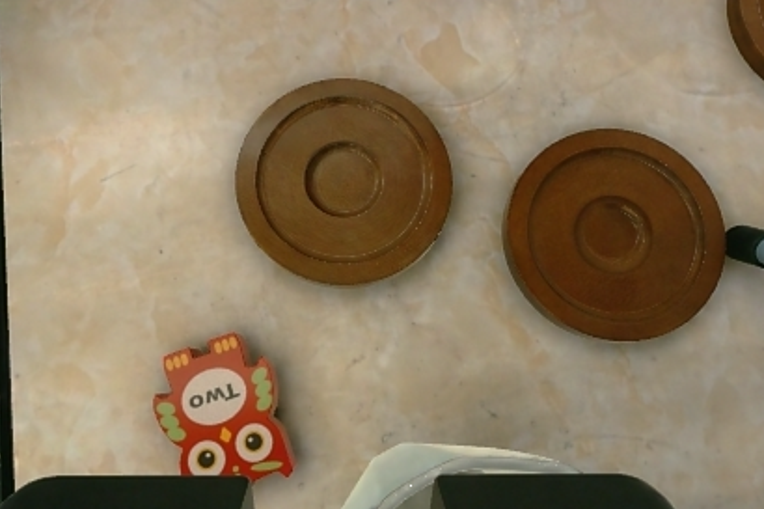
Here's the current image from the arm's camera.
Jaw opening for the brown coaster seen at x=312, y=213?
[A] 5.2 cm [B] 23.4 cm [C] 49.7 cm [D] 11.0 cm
[D]
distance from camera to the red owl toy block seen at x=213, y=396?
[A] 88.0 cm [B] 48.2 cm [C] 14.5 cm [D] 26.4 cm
[D]
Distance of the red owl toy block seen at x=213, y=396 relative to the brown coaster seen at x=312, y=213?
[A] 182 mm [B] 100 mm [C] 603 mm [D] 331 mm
[B]
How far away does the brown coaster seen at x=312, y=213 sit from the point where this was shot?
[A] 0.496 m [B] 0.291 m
[B]
